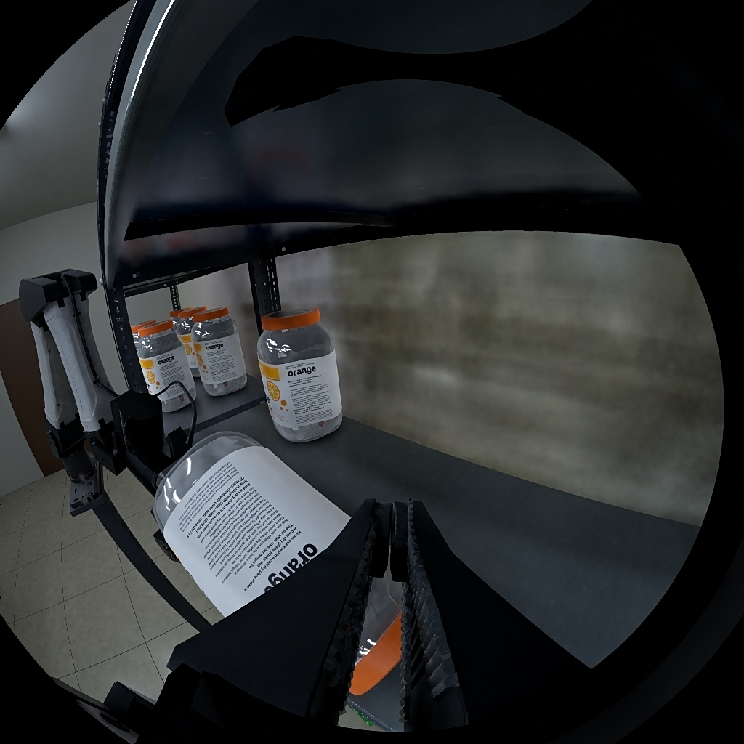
**Question:** Is 30 inches more than the distance from the fingertips to the orange lid jar at (291, 336)?
**Answer:** Yes

**Question:** Is 13 inches more than the distance from the fingertips to point (296, 185)?
**Answer:** Yes

**Question:** Is 32 inches more than the distance from the fingertips to point (73, 349)?
**Answer:** Yes

**Question:** Is 7.3 inches more than the distance from the fingertips to point (77, 312)?
**Answer:** No

